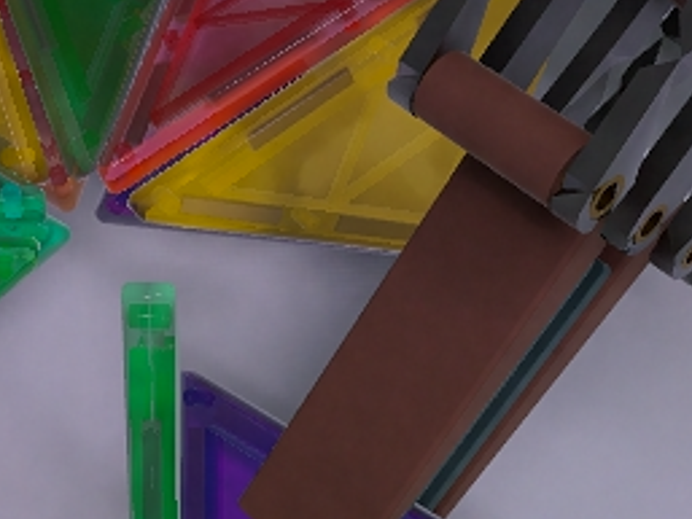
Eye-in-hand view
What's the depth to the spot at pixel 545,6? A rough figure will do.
about 18 cm
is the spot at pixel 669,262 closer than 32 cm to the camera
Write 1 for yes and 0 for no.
1
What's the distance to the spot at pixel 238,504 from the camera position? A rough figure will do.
about 20 cm
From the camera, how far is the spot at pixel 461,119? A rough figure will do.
about 17 cm
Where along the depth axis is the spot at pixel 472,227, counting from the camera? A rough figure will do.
about 19 cm
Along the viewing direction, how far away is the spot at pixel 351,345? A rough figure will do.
about 19 cm
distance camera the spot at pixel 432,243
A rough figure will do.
about 19 cm
